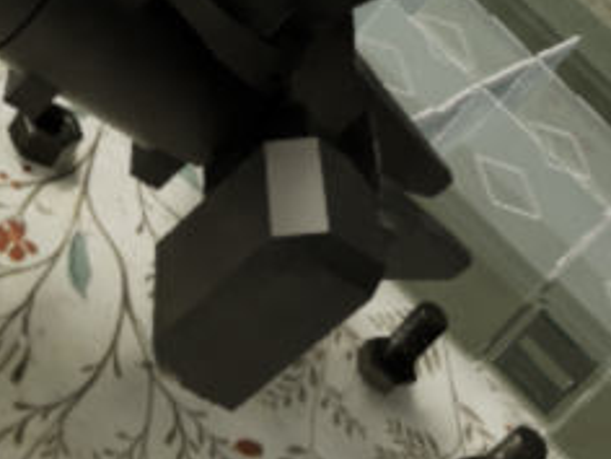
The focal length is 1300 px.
Q: How far away does the surface at (107, 369) sit from the point where this was shot? A rough figure will do.
A: 39 centimeters
Q: how far away is the surface at (78, 449) from the camera in this shot
A rough figure will do.
A: 37 centimeters
Q: Give the 3D distance separating the black nut at pixel (34, 146) and the surface at (78, 449). A rough figure will do.
A: 11 centimeters
Q: Which object lies further away from the lens, the surface at (236, 117) or the black nut at pixel (34, 146)?
A: the black nut at pixel (34, 146)
Q: In this picture, how far from the camera is the surface at (332, 45)? A rough figure will do.
A: 39 centimeters
Q: Estimate the distance from the camera to the surface at (412, 444). A rough figure will do.
A: 45 centimeters
